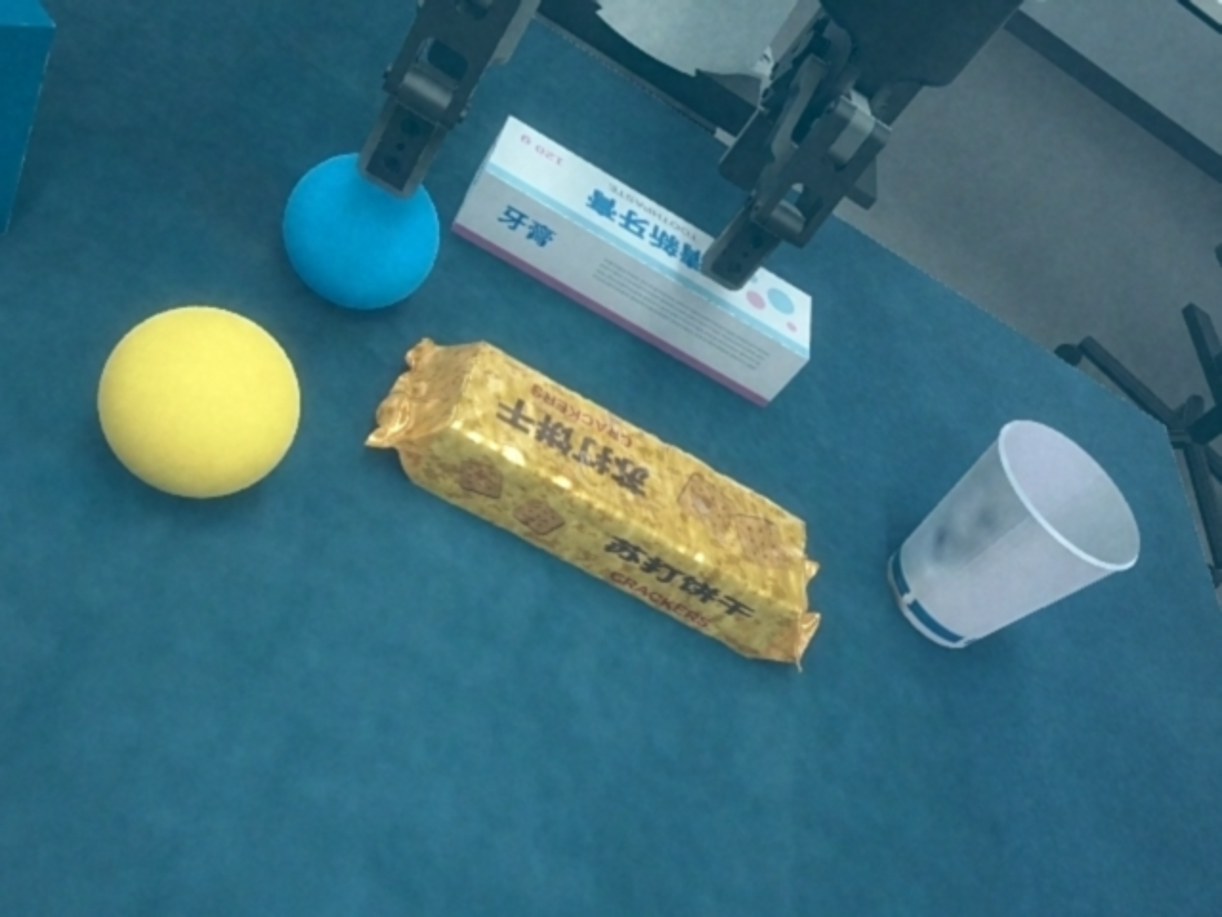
<question>More than 4 inches wide: is that true of the gold cookie pack at pixel (487, 430)?</question>
<answer>No.</answer>
<question>Test: the white cup at pixel (1035, 499) width greater than 6 inches?</question>
<answer>No.</answer>
<question>What's the span of the white cup at pixel (1035, 499) along its longest direction in inches?</question>
<answer>I'd say 4.4 inches.</answer>
<question>Is the width of the yellow ball at pixel (191, 402) above 3.1 inches?</question>
<answer>No.</answer>
<question>Can you estimate how long the gold cookie pack at pixel (487, 430) is in inches?</question>
<answer>Approximately 7.3 inches.</answer>
<question>Give me the depth of the yellow ball at pixel (191, 402). Report lengths in inches.</question>
<answer>It's 13.8 inches away.</answer>
